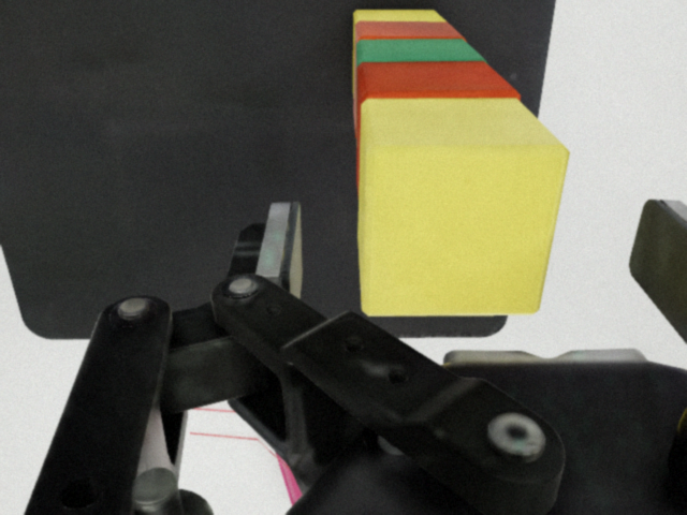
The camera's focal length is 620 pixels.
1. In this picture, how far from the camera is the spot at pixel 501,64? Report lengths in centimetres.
About 38.3 cm
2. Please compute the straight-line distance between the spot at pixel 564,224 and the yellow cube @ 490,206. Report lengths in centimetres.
About 30.8 cm
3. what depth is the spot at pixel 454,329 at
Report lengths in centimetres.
About 47.9 cm
